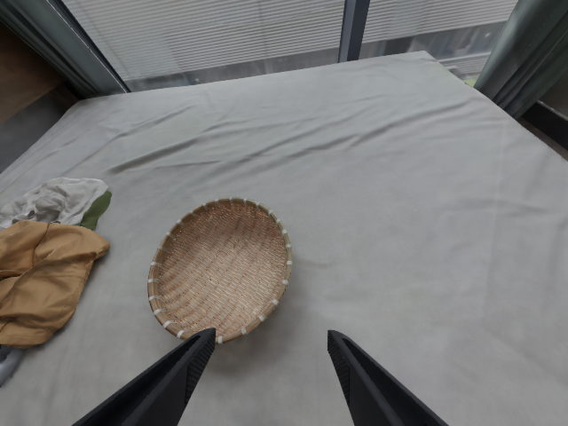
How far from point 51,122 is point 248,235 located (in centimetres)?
150.9

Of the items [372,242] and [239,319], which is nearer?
[239,319]

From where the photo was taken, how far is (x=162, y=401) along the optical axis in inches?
1.81

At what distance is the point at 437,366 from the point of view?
27.6 centimetres

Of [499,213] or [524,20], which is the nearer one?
[499,213]

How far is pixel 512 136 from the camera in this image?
1.713ft

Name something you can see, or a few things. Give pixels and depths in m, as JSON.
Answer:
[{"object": "olive green garment", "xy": [104, 201], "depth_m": 0.546}, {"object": "woven basket", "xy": [154, 272], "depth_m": 0.332}]

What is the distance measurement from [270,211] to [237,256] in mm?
143

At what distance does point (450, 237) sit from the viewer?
0.384 meters

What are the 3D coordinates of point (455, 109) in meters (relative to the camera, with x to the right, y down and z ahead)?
(0.623, -0.375, 0.623)

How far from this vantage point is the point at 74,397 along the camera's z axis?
30.8 centimetres

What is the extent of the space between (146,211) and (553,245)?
3.227 ft

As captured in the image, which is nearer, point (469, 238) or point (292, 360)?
point (292, 360)

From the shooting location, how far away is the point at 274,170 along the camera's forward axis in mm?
557

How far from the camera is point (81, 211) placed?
52.4cm

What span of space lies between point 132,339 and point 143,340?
24mm

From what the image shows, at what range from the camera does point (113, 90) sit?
102.4cm

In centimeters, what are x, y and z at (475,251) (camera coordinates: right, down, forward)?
(40.5, 8.2, 36.3)
